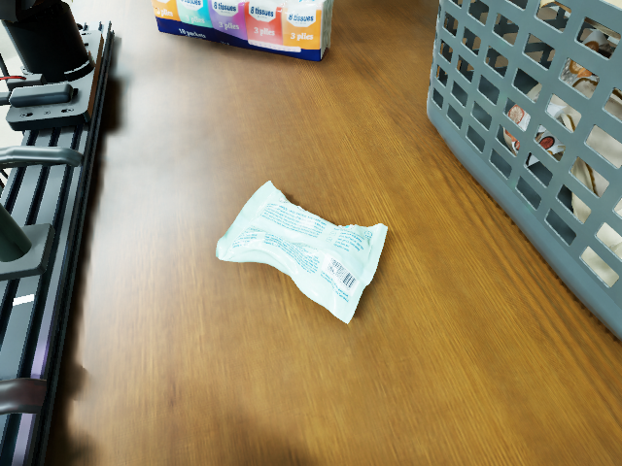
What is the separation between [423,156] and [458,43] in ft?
0.372

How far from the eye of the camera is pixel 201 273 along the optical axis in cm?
31.2

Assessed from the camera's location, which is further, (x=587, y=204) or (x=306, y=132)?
(x=306, y=132)

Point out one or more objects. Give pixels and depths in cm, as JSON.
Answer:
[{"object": "dark grey plastic basket", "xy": [532, 208], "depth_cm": 30.3}]

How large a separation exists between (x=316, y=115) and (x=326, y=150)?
6.9 centimetres

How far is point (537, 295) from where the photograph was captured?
305 mm

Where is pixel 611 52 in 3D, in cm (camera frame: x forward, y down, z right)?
(31.8, -14.1, 23.5)

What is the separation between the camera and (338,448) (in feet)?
0.758

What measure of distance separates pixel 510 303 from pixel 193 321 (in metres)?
0.229

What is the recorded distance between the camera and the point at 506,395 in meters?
0.254

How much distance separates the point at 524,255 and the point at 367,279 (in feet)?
0.472

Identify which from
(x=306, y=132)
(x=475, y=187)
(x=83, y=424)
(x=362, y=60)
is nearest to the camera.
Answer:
(x=83, y=424)

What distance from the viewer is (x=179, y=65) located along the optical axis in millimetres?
543

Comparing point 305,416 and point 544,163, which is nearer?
point 305,416

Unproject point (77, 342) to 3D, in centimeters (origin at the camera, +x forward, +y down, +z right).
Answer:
(27.1, 7.3, -15.5)

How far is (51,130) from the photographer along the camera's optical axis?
0.400 m

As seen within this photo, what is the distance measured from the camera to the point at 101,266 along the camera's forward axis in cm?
31.4

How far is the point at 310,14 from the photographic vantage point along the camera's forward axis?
50.5 centimetres
